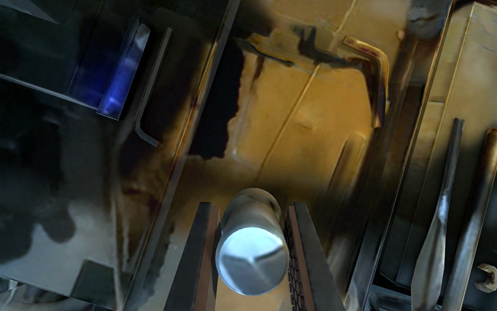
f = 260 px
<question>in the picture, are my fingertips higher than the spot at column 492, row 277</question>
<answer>Yes.</answer>
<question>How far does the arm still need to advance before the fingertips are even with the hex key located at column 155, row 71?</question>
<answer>13.9 cm or so.</answer>
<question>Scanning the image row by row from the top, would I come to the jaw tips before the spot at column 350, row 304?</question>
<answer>Yes.</answer>
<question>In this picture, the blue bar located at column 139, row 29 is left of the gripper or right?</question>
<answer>Left for the blue bar located at column 139, row 29.</answer>
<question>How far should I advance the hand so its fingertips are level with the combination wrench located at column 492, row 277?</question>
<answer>The combination wrench located at column 492, row 277 is 6.6 cm ahead.</answer>
